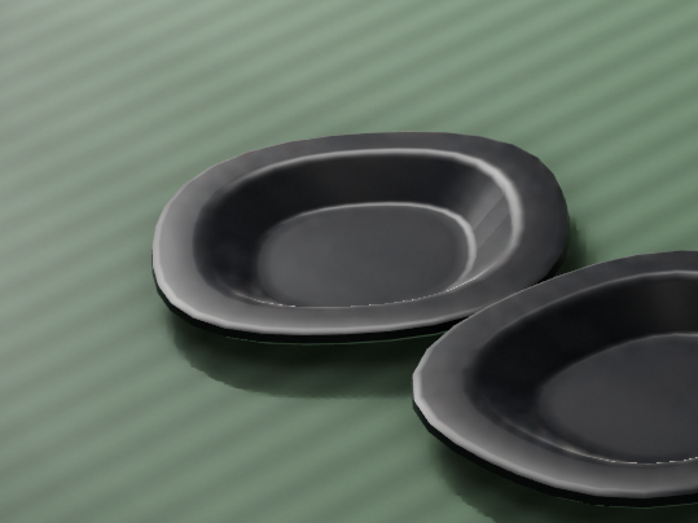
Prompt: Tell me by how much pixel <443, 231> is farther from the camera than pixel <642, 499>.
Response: The additional distance from the camera to pixel <443, 231>, beyond pixel <642, 499>, is 0.080 m.

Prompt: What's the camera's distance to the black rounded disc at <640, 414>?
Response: The black rounded disc at <640, 414> has a depth from the camera of 0.521 m.

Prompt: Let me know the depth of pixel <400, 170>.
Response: The distance from the camera to pixel <400, 170> is 0.586 m.

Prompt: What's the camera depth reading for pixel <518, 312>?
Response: The depth of pixel <518, 312> is 0.538 m.

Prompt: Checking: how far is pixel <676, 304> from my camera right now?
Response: The camera sees pixel <676, 304> at a depth of 0.540 m.

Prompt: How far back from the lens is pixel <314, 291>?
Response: Relative to the camera, pixel <314, 291> sits at a depth of 0.563 m.

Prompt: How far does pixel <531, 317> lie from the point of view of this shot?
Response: Pixel <531, 317> has a depth from the camera of 0.537 m.

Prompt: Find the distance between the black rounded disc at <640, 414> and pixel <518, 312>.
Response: The real-world distance between the black rounded disc at <640, 414> and pixel <518, 312> is approximately 0.027 m.

